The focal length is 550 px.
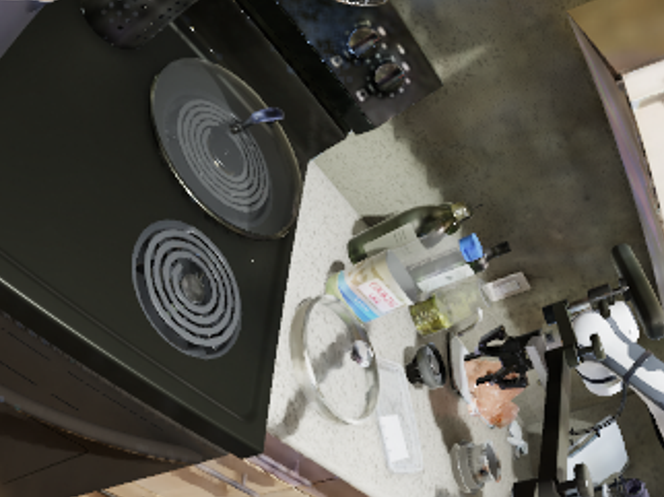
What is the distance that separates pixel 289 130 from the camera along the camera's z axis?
3.187 feet

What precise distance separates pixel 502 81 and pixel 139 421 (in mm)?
859

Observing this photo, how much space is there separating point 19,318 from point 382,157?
0.838m

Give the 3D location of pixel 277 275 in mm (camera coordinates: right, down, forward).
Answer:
(-77, 37, 784)

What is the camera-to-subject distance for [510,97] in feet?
3.355

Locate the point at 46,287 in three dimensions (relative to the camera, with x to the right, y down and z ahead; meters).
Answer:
(-0.256, 0.025, 0.451)

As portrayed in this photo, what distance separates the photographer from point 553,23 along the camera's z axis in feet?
2.971

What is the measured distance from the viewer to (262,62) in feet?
2.907

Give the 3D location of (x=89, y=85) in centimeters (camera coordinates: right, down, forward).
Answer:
(-28.8, -20.5, 60.8)

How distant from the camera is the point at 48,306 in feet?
1.457

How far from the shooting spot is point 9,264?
425 millimetres

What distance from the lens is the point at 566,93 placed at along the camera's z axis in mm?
999

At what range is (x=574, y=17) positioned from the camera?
853 mm

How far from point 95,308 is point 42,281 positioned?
6.3 cm

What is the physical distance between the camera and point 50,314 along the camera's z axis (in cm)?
44.3
